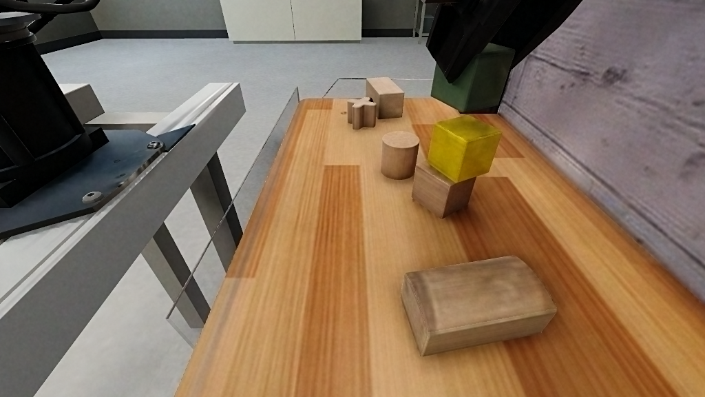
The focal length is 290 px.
Question: Is the camera closer to the plain wooden cylinder @ (403, 156) than to the plain wooden arch block @ (393, 107)?
A: No
B: Yes
Answer: B: Yes

Question: Is the camera closer to the plain wooden cube @ (432, 189) than to the green block @ (474, 81)?
A: No
B: Yes
Answer: A: No

Question: Is the camera closer to the yellow block @ (463, 152) than to the spot at pixel (593, 359)?
A: Yes
B: No
Answer: B: No

Question: How long would a straight line from the plain wooden cylinder @ (403, 156) to the yellow block @ (463, 152) be?
A: 5.8 cm
B: 10.5 cm
C: 34.1 cm
D: 18.9 cm
Answer: A: 5.8 cm

Question: Check whether the distance from the camera to the spot at pixel (337, 307) is below 8 cm.
A: No
B: Yes
Answer: A: No

Question: I need to know which is nearer the camera, the spot at pixel (370, 88) or the spot at pixel (439, 284).
A: the spot at pixel (439, 284)
B: the spot at pixel (370, 88)
Answer: A: the spot at pixel (439, 284)

Question: As seen in the photo, which lies farther from the camera: the spot at pixel (495, 50) or the spot at pixel (332, 395)?
A: the spot at pixel (332, 395)
B: the spot at pixel (495, 50)
Answer: B: the spot at pixel (495, 50)

